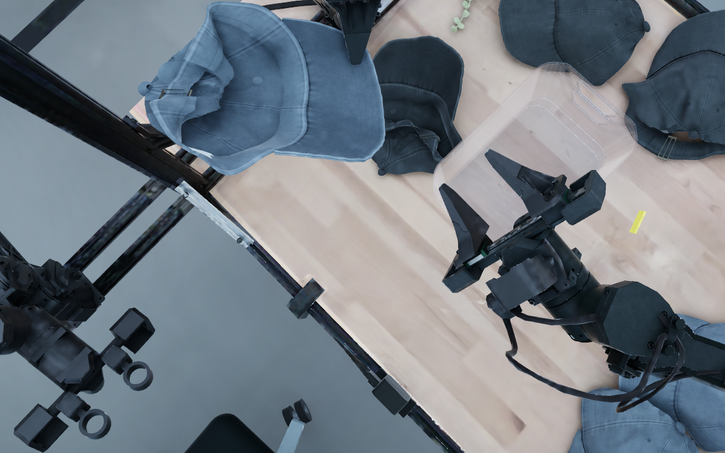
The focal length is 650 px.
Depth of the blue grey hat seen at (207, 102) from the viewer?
61.8 centimeters
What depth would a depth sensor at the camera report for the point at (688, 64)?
92.8 centimeters
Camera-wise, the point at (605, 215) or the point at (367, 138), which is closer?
The point at (367, 138)
